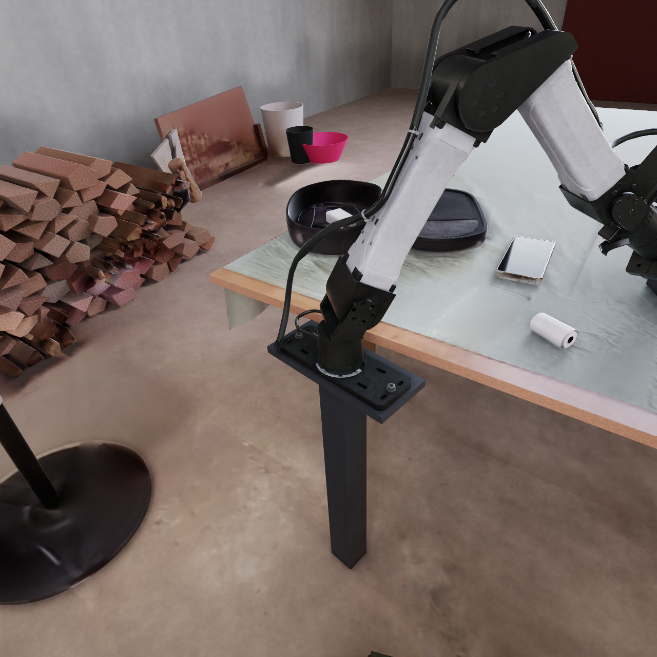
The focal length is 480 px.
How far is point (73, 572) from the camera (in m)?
0.961
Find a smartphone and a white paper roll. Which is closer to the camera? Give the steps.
Smartphone: at (514, 265), depth ≈ 88.3 cm
White paper roll: at (543, 325), depth ≈ 70.8 cm
Depths: 70.8 < 88.3
Closer: white paper roll
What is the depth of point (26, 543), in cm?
100.1
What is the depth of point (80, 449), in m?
1.221
